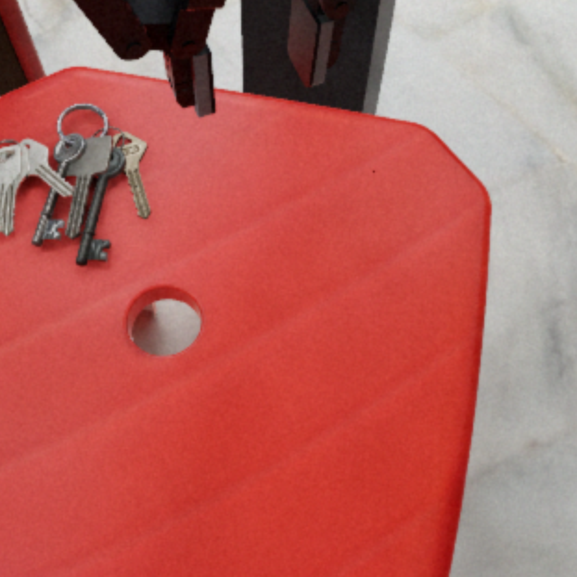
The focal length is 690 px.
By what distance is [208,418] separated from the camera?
0.279m

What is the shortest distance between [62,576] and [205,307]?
0.425 ft

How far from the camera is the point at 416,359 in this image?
293 millimetres

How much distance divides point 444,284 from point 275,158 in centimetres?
10.4

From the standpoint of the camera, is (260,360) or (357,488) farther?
(260,360)

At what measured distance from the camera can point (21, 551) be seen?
24.8 centimetres

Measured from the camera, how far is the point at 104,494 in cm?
26.2

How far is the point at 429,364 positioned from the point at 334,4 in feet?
0.506

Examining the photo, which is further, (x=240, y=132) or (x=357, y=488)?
(x=240, y=132)

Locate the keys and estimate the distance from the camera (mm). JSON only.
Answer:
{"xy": [78, 164], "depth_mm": 326}

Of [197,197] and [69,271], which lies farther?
[197,197]

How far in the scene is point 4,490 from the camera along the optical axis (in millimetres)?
259

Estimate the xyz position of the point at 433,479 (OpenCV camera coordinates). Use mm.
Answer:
(59, 78, 270)

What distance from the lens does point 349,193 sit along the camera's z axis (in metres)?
0.330

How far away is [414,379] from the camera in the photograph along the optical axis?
0.949 feet

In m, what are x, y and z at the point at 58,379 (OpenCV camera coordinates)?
(-0.096, 0.041, 0.282)

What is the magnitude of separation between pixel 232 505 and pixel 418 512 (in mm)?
72

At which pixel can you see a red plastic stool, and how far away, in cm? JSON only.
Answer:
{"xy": [355, 299], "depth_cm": 30.5}

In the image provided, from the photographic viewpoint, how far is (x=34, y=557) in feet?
0.814
